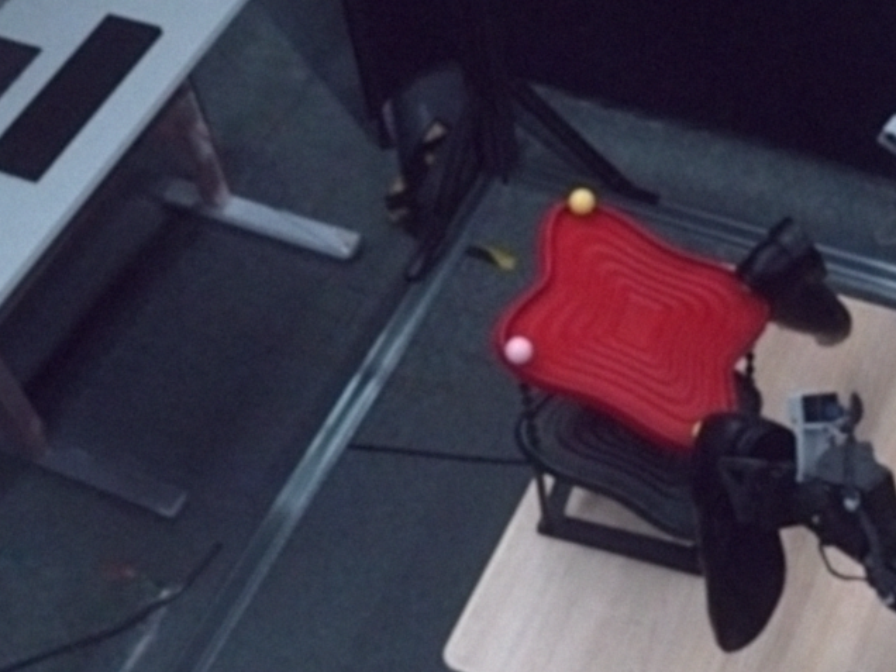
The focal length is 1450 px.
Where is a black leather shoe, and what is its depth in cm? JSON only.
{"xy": [805, 302], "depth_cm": 190.4}
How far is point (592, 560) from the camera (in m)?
2.041
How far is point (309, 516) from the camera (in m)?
2.960
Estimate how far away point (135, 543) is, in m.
2.975
